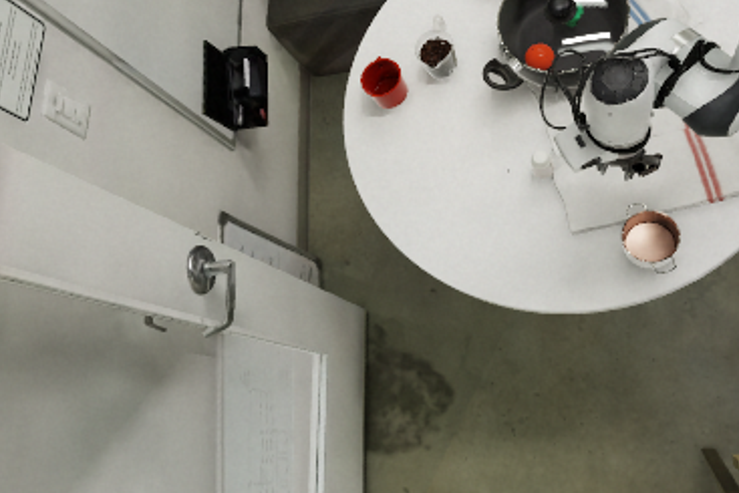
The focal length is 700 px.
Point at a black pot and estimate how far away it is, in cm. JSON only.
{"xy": [508, 67], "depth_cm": 137.7}
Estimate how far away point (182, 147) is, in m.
1.670
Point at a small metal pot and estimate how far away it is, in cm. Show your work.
Position in the image: (659, 240)
Endpoints: (622, 232), (678, 246)
Apparent span = sqrt((678 - 622)^2 + (246 - 232)^2) = 58 px
Actual span: about 9.9 cm
Distance from the camera = focal length * actual span / apparent span = 700 * 9.9 / 58 = 119.5 cm
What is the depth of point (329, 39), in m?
2.242
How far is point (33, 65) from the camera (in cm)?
124.1
